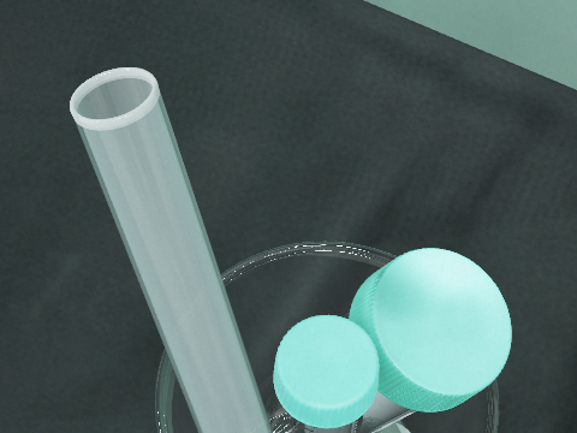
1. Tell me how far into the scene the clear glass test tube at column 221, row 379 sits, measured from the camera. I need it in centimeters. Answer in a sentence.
That's 25.8 centimetres.
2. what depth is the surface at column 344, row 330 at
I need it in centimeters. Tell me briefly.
Looks like 24.4 centimetres.
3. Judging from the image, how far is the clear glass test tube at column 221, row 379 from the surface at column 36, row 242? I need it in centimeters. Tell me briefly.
Best guess: 15.0 centimetres.
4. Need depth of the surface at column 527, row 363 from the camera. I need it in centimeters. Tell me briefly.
37.1 centimetres, roughly.
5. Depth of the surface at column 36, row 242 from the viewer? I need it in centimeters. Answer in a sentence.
It's roughly 39.0 centimetres from the lens.
